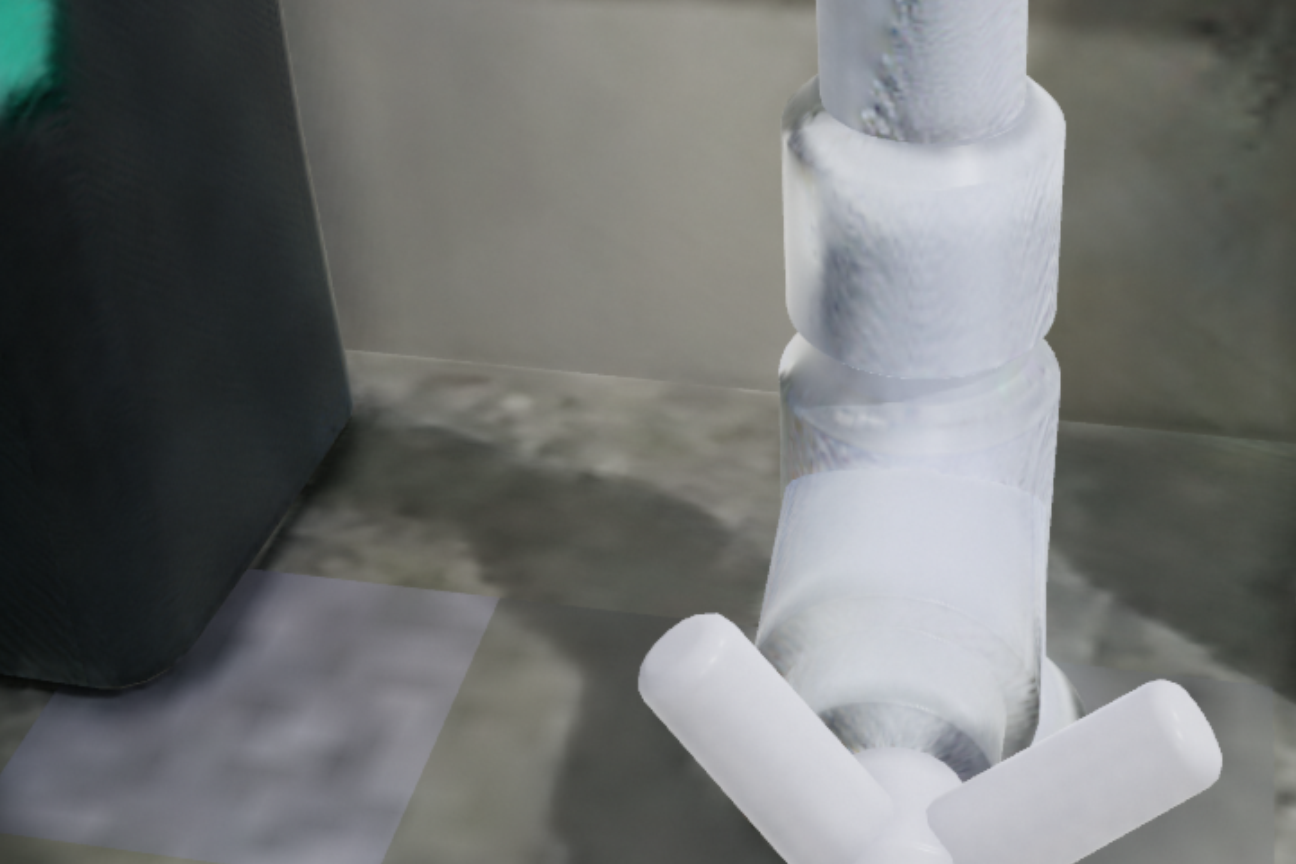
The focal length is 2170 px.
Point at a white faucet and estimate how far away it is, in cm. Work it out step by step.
Position in the image: (905, 340)
Opposite edges: (901, 142), (923, 752)
Apparent size = √((923 − 901)² + (752 − 142)²) = 610 px
Real size ≈ 5.4 cm
Distance = focal length × real size / apparent size = 2170 × 5.4 / 610 = 19.2 cm
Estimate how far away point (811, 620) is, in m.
0.197
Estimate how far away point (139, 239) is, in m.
0.241
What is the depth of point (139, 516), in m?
0.249
